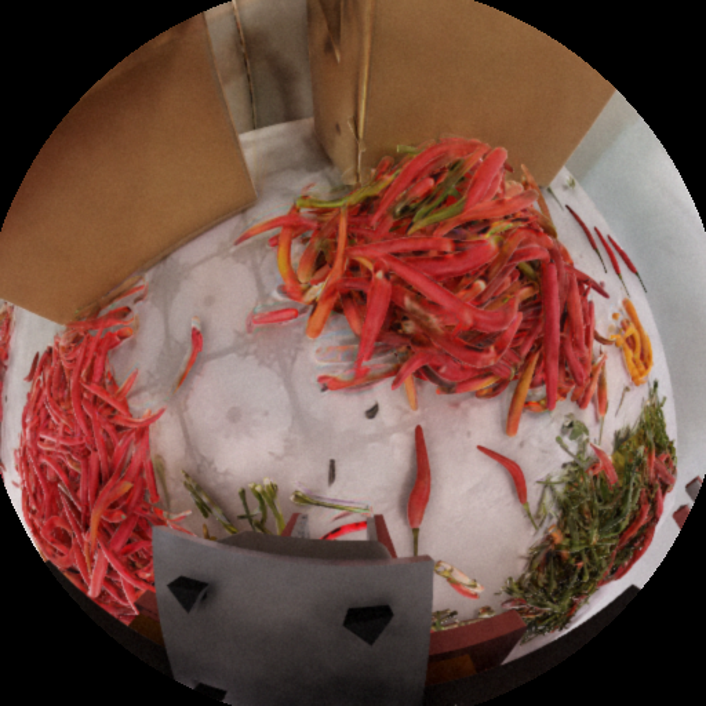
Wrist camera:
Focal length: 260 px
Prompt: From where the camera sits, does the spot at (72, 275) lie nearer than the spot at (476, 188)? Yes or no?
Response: No.

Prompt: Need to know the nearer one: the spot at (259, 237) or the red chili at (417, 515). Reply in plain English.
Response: Of the spot at (259, 237) and the red chili at (417, 515), the one in front from the camera's view is the red chili at (417, 515).

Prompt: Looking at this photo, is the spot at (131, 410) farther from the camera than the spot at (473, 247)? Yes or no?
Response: Yes.

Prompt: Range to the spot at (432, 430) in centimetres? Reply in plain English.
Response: The camera sees the spot at (432, 430) at a depth of 15.0 cm.

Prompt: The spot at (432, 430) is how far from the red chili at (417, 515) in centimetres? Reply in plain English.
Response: The red chili at (417, 515) and the spot at (432, 430) sit about 5.3 cm from each other.

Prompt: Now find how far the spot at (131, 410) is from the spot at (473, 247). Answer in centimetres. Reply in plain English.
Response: The spot at (473, 247) and the spot at (131, 410) sit about 25.7 cm from each other.

